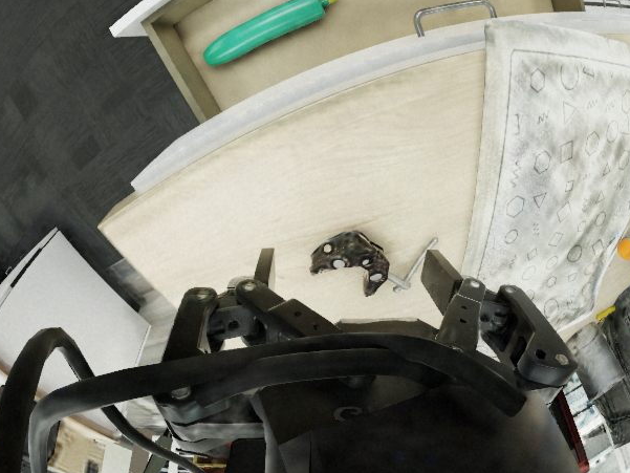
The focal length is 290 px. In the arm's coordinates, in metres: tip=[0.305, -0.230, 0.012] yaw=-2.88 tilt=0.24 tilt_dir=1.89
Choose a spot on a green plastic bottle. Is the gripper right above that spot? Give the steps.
Green plastic bottle: at (284, 18)
Going straight down, the gripper lands at: (335, 198)
Error right in the image ≈ -0.050 m
Error up in the image ≈ 0.161 m
Image right, in the arm's axes = (cos(yaw), sin(yaw)) = (cos(-2.88), sin(-2.88)) = (-0.966, -0.259)
Image up, in the arm's axes = (-sin(yaw), cos(yaw)) = (0.259, -0.966)
Move = error right × image right + error up × image up = -0.050 × (-0.966, -0.259) + 0.161 × (0.259, -0.966) = (0.090, -0.143) m
New position = tip + move = (0.305, -0.230) + (0.090, -0.143) = (0.395, -0.373) m
Distance to move = √(0.090² + (-0.143)²) = 0.169 m
Lined up (within 0.02 m)? 0.169 ≥ 0.02, so no
